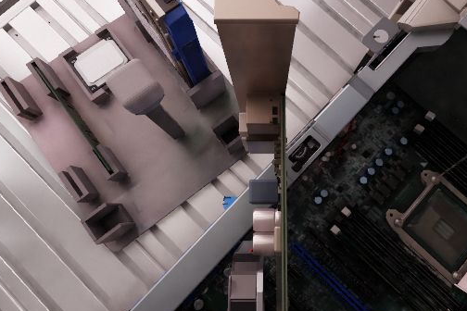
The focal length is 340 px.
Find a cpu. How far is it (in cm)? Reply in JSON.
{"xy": [92, 67], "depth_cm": 36.6}
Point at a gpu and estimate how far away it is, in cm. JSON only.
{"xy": [270, 23], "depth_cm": 7.6}
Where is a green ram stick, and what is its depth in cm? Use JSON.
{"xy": [71, 112], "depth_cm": 34.6}
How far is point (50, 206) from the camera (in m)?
0.355
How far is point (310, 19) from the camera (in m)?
0.405
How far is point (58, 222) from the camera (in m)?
0.353
